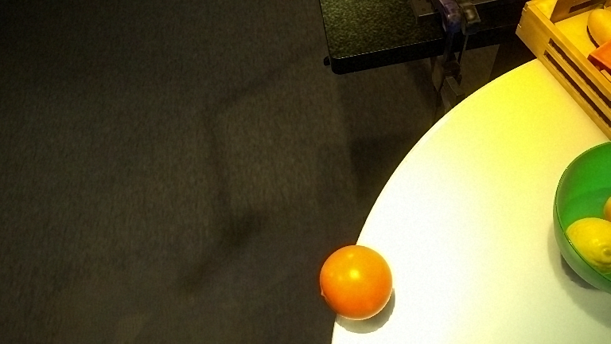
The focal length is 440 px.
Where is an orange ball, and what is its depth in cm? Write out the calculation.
Position in the image: (359, 274)
Edge pixels: (330, 256), (382, 308)
Size in pixels = √((382 - 330)² + (308 - 256)²) = 74 px
Real size ≈ 6.9 cm
Depth = focal length × real size / size in pixels = 440 × 6.9 / 74 = 41.0 cm
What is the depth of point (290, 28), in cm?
224.1
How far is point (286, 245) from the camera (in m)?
1.651
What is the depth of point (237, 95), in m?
2.068
